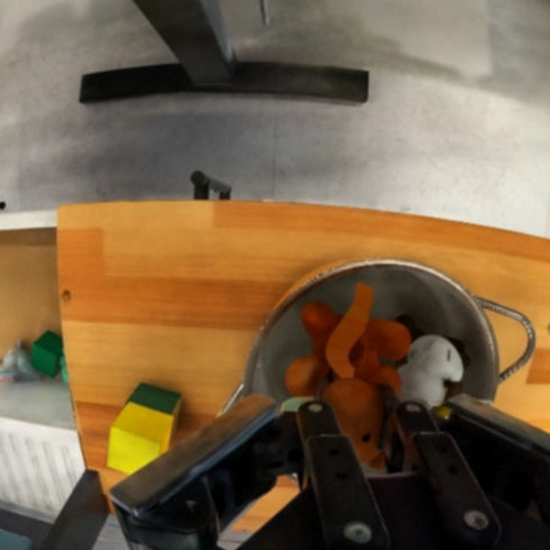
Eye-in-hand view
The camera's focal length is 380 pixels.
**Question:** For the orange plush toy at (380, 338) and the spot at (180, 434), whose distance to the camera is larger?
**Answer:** the spot at (180, 434)

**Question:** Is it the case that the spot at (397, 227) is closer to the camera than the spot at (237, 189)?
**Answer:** yes

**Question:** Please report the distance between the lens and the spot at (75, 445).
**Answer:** roughly 24.6 cm

